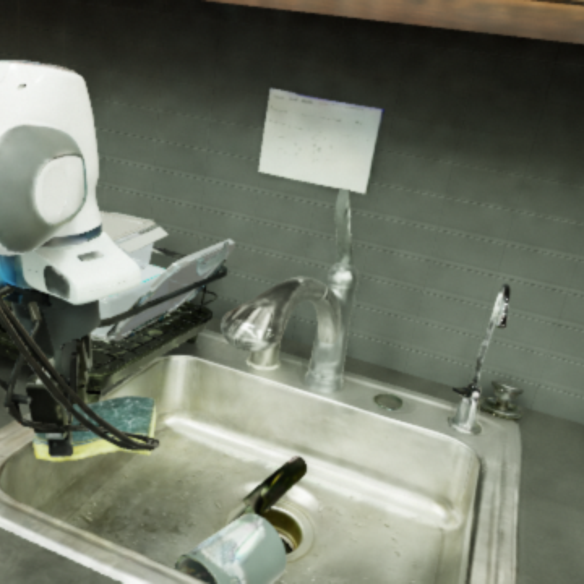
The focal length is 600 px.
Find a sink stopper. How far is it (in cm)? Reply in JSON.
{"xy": [498, 409], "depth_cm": 86.3}
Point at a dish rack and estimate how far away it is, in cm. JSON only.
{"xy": [171, 296], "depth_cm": 78.2}
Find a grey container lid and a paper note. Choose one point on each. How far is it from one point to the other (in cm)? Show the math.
Grey container lid: pixel (164, 283), depth ≈ 73.3 cm
Paper note: pixel (307, 137), depth ≈ 90.6 cm
Gap across the image ≈ 28.9 cm
Depth gap = 90.6 − 73.3 = 17.3 cm
Distance = √(gap across the image² + depth gap²) = √(28.9² + 17.3²) = 33.7 cm
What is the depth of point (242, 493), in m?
0.82
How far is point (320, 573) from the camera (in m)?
0.70
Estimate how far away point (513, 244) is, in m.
0.84
